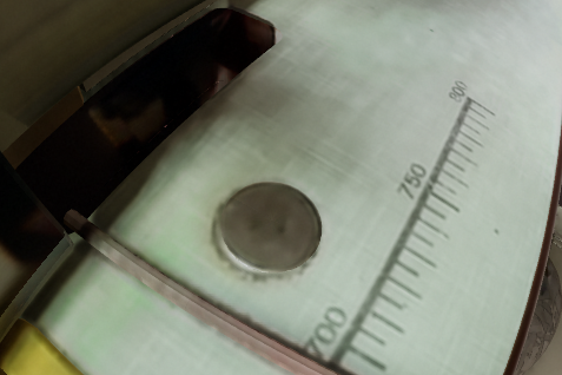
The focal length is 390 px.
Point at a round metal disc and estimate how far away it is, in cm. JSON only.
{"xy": [286, 227], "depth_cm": 9.2}
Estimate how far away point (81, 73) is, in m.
0.083
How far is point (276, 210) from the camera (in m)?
0.093
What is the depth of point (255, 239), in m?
0.090
